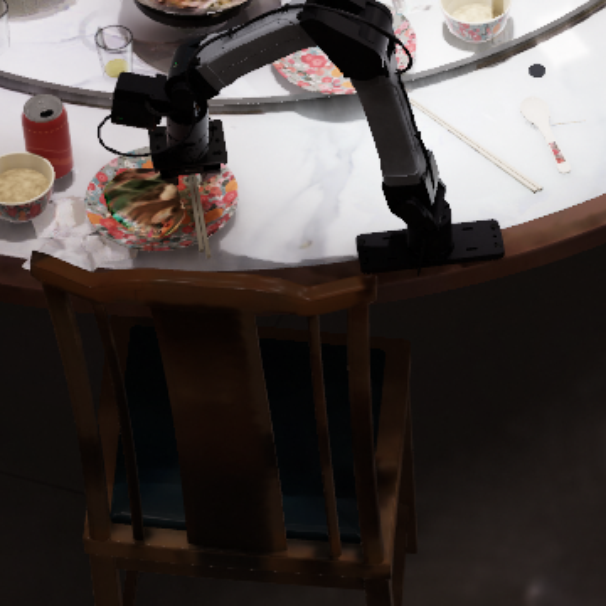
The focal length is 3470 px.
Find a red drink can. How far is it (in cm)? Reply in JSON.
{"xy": [46, 130], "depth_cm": 480.7}
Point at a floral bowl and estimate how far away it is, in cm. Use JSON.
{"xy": [29, 186], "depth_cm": 482.3}
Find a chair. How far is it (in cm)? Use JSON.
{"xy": [226, 467], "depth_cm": 465.3}
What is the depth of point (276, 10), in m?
4.500
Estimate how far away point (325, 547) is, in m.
4.791
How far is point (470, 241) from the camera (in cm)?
476.0
